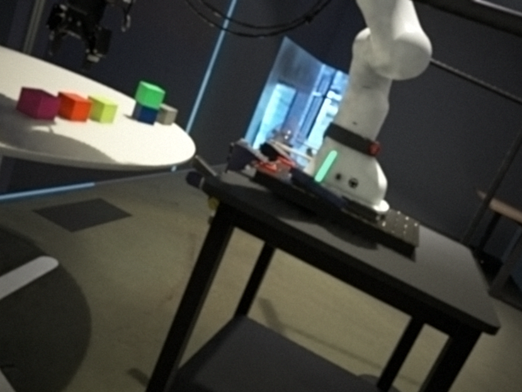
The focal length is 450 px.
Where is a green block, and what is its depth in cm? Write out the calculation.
Position in the image: (144, 91)
Endpoints: (137, 91), (161, 99)
Span in pixels = √((161 − 137)² + (99 − 91)²) = 25 px
Actual span ≈ 7.2 cm
Distance from the camera = focal length × actual span ÷ span in pixels = 450 × 7.2 ÷ 25 = 129.6 cm
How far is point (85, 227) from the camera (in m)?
2.094
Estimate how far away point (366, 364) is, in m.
2.002
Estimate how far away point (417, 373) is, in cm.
212.0
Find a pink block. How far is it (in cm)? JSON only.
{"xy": [47, 104], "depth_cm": 93.6}
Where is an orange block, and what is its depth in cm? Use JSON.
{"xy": [70, 109], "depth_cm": 100.9}
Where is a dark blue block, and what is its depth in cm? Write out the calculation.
Position in the image: (144, 115)
Endpoints: (133, 109), (156, 118)
Span in pixels = √((156 − 133)² + (118 − 109)²) = 25 px
Actual span ≈ 7.0 cm
Distance from the camera = focal length × actual span ÷ span in pixels = 450 × 7.0 ÷ 25 = 126.0 cm
